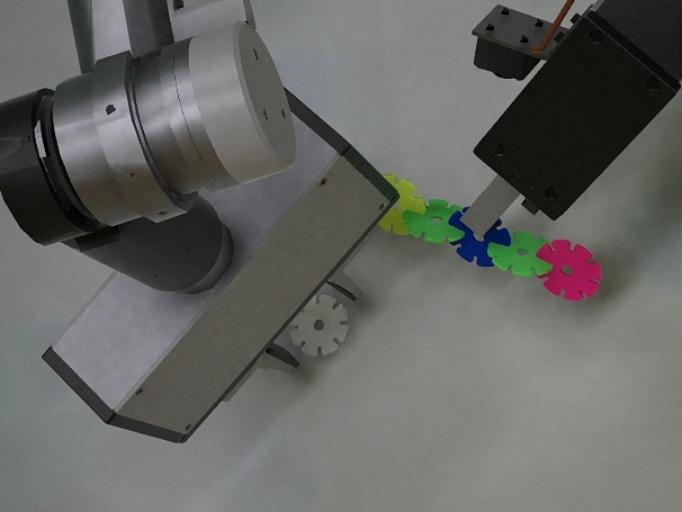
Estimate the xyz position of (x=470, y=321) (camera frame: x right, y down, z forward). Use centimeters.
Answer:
(6.6, 3.3, 80.8)

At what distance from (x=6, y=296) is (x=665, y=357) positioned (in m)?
0.364

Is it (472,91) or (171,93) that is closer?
(171,93)

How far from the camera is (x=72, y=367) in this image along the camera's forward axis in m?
0.664

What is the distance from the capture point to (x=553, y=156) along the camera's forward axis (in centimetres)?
61.2

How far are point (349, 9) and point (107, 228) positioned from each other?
341mm

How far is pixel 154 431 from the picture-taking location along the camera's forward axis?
0.696 m

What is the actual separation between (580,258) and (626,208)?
8.1 cm

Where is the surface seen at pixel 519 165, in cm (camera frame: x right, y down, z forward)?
(7.0, -3.5, 62.2)

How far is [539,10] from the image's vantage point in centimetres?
83.4

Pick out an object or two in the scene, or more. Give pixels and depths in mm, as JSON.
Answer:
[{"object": "green snowflake block", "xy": [529, 245], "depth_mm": 749}, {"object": "white snowflake block", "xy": [298, 337], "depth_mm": 830}]

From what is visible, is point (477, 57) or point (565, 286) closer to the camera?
point (477, 57)

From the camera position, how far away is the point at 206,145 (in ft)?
1.647

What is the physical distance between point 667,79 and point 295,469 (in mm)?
332

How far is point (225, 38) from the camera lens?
504mm

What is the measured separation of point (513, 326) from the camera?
801 mm

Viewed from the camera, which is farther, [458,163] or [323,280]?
[458,163]

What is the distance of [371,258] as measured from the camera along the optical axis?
83.1 cm
